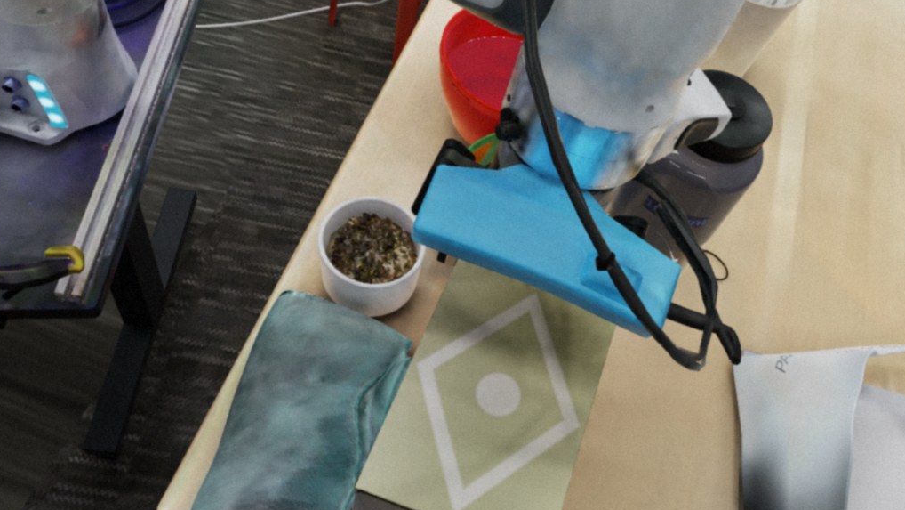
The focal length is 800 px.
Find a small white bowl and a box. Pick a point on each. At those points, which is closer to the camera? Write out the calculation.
Small white bowl: at (403, 290), depth ≈ 61.5 cm
Box: at (494, 425), depth ≈ 45.1 cm
Compare the depths: 45.1 < 61.5
Answer: box
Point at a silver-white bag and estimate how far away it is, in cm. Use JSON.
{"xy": [813, 412], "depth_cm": 59.4}
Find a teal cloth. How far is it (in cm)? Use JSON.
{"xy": [302, 501], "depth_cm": 52.7}
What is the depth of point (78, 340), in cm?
156.5
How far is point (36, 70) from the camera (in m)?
0.81
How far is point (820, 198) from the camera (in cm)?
80.1
